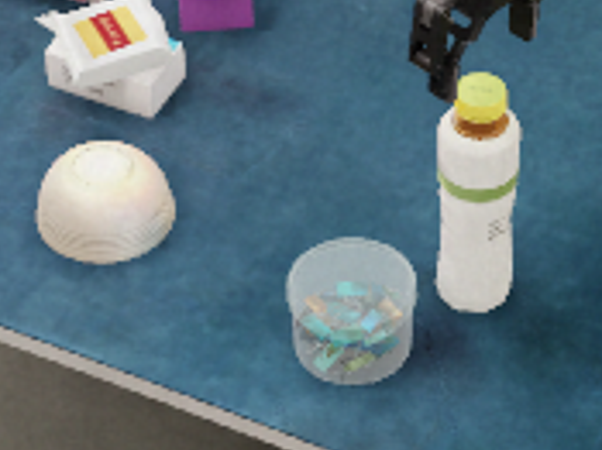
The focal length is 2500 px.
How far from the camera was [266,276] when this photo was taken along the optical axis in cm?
206.4

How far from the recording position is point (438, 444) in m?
1.933

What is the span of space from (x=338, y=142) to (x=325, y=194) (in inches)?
2.56

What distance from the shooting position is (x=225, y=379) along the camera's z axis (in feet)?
6.513

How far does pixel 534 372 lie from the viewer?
1.983 m

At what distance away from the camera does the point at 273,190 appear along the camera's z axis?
2.136 m

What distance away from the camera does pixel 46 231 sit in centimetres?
209.1

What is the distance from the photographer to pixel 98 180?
2.067 metres

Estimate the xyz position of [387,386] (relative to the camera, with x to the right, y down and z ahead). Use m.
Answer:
(0.068, 0.128, 1.976)

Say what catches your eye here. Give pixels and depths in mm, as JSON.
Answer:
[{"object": "white bottle", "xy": [473, 204], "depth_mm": 1944}, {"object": "white packaged snack", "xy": [135, 46], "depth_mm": 2171}]

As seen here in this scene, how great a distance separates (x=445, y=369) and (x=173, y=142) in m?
0.351

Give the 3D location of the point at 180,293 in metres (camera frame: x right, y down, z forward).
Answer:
(-0.099, 0.056, 2.053)

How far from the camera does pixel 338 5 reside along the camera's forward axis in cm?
230.6
